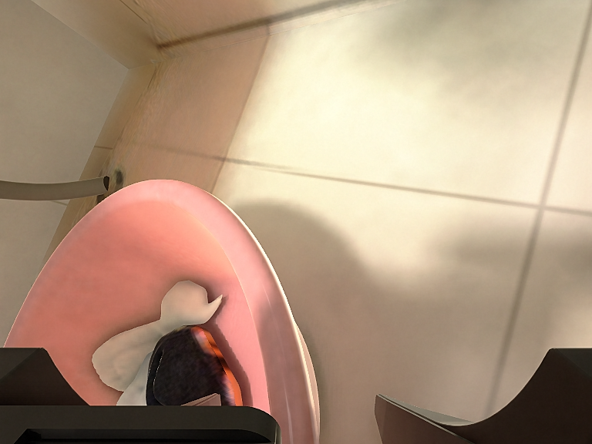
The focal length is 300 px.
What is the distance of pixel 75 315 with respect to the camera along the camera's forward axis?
0.900 ft

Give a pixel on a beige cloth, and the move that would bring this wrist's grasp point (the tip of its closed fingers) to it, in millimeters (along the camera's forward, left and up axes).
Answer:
[127, 352], offset (138, 161, -37)

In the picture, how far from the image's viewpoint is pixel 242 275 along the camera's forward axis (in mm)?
132

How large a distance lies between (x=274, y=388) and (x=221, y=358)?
168 mm

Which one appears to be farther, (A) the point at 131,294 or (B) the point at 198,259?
(A) the point at 131,294

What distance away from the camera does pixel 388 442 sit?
0.401ft

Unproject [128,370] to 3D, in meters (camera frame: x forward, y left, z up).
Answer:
(0.282, 0.160, -0.142)

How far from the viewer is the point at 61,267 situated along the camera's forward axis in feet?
0.843

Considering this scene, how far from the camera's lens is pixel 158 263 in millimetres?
275

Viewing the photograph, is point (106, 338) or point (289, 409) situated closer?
point (289, 409)

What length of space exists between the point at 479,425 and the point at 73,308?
323 millimetres

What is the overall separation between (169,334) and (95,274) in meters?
0.087

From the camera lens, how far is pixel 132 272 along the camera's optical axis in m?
0.278

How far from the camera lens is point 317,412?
0.642 feet

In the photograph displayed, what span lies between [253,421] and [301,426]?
0.259 ft

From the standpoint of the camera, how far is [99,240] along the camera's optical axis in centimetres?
25.1

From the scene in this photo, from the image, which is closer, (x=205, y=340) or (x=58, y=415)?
(x=58, y=415)

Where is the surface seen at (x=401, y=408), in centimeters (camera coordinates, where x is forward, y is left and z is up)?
(10.8, -3.9, -6.8)
